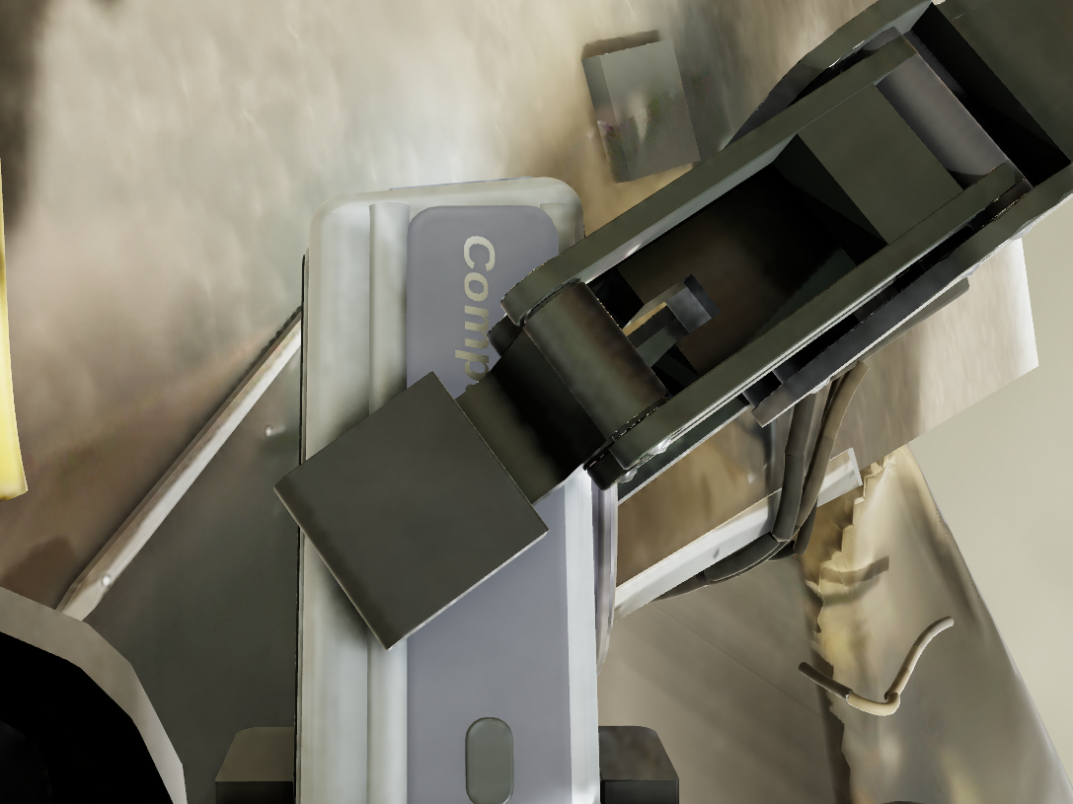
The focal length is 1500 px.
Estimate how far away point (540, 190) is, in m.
0.150
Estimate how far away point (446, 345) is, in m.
0.145
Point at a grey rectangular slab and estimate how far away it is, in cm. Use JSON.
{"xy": [633, 87], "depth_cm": 57.3}
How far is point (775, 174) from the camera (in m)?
0.144
